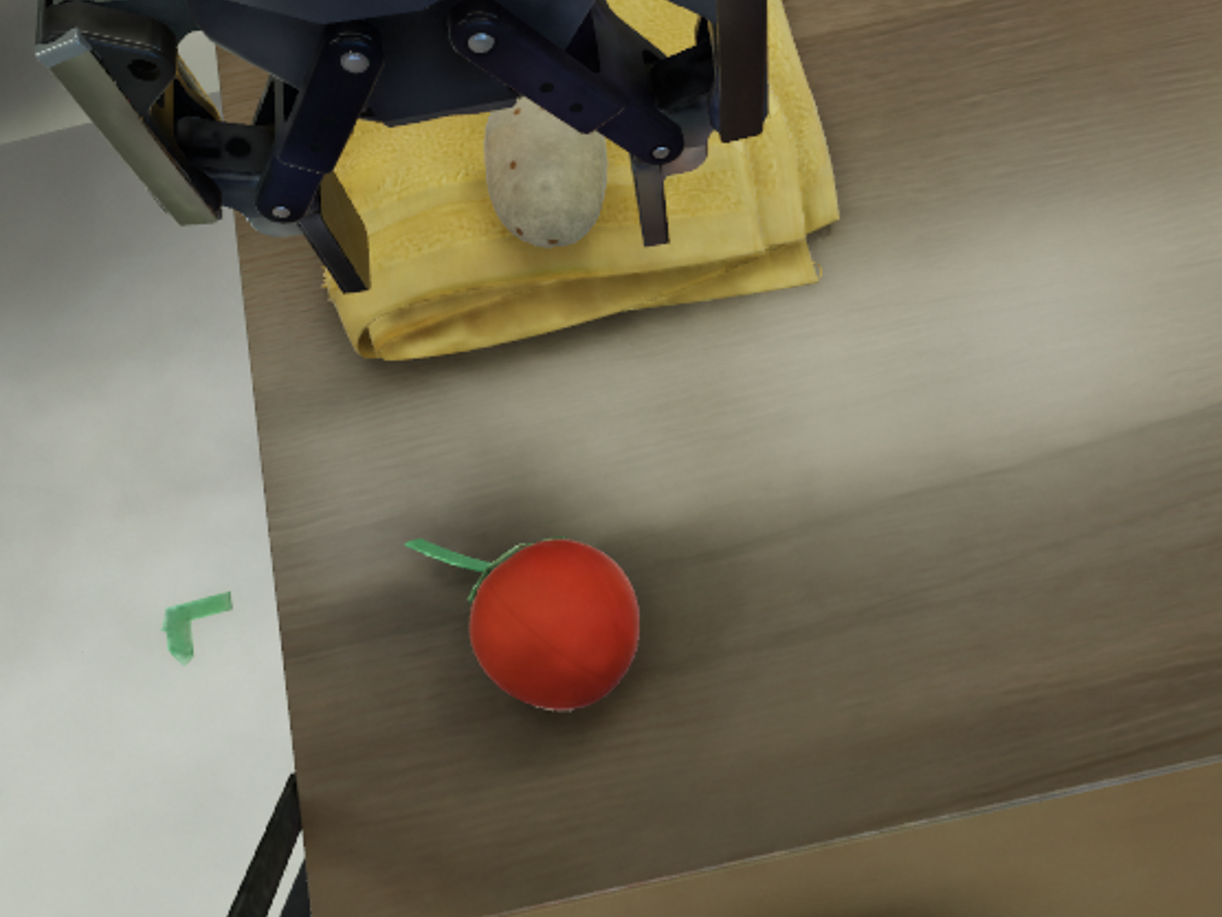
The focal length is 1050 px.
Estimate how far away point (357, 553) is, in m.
0.36
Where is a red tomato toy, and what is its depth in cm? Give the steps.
Position in the image: (585, 643)
Opposite edges: (470, 641), (606, 556)
Apparent size = √((606 - 470)² + (641 - 556)²) = 160 px
Physical size ≈ 4.7 cm
Distance = focal length × physical size / apparent size = 1050 × 4.7 / 160 = 30.8 cm
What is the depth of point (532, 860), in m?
0.33
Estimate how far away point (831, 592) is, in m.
0.35
